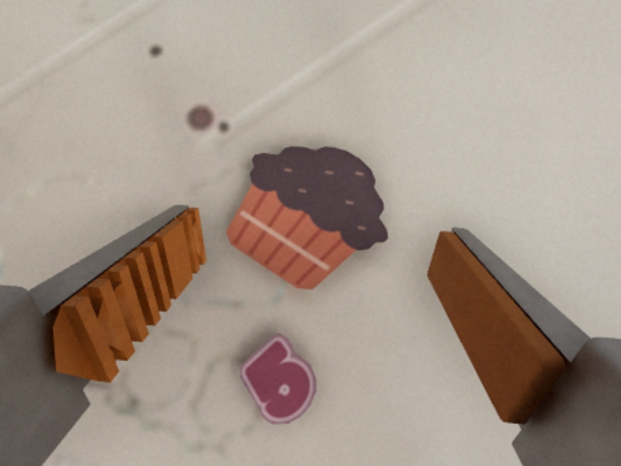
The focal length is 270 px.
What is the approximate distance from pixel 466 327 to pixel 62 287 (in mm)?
69

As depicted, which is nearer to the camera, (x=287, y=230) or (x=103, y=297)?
(x=103, y=297)

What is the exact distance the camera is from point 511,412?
38 mm

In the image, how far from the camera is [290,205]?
0.090 metres

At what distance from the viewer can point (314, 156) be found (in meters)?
0.091

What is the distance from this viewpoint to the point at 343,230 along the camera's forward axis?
88 millimetres

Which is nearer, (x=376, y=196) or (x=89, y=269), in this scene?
(x=89, y=269)

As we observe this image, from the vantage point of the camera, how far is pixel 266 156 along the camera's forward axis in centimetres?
9.2

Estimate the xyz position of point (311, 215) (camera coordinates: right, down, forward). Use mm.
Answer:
(1, -6, 89)

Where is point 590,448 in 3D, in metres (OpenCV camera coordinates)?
(0.032, 0.024, 0.029)

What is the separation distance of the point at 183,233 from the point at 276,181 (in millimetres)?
38

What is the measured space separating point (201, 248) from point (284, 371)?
0.047 meters

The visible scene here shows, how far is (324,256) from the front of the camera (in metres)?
0.088

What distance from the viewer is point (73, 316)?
0.125ft

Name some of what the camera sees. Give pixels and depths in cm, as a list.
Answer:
- cupcake cutout [337, 205]: 8.9 cm
- maroon cutout [277, 366]: 8.6 cm

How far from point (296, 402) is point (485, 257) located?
0.228 ft

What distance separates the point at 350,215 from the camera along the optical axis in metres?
0.089
